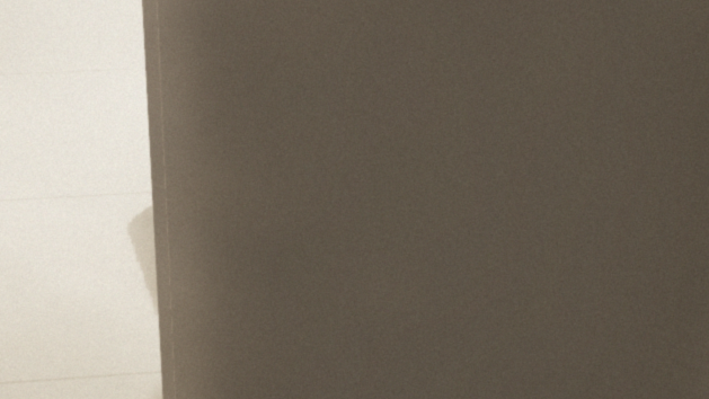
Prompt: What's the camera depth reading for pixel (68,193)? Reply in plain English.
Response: From where the picture was taken, pixel (68,193) is about 273 cm away.

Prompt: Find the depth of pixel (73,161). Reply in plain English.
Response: The depth at pixel (73,161) is 284 cm.

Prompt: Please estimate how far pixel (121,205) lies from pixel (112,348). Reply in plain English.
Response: Pixel (121,205) and pixel (112,348) sit about 46 cm from each other.

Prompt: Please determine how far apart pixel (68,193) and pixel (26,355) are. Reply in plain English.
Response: The distance separating pixel (68,193) and pixel (26,355) is roughly 53 cm.

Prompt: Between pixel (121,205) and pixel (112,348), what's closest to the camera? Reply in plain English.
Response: Of pixel (112,348) and pixel (121,205), the one nearer the lens is pixel (112,348).

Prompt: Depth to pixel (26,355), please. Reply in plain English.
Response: Pixel (26,355) is at a depth of 227 cm.

